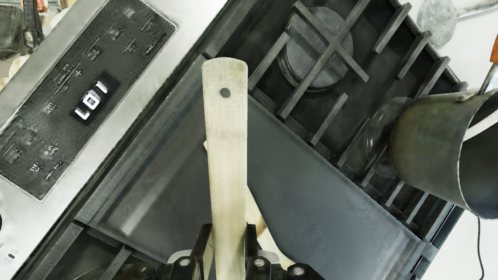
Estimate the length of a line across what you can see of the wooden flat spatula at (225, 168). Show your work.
Real size ≈ 2.3 cm
Edges: (208, 168), (246, 168)
Size in pixels = 246 − 208 = 38 px
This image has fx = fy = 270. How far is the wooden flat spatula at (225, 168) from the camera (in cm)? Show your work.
Distance = focal length × real size ÷ size in pixels = 270 × 2.3 ÷ 38 = 16.3 cm
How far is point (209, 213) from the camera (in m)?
0.342
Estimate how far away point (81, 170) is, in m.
0.303
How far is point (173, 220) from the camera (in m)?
0.329
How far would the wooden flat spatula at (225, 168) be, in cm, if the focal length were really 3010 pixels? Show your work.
Distance = focal length × real size ÷ size in pixels = 3010 × 2.3 ÷ 38 = 182.2 cm
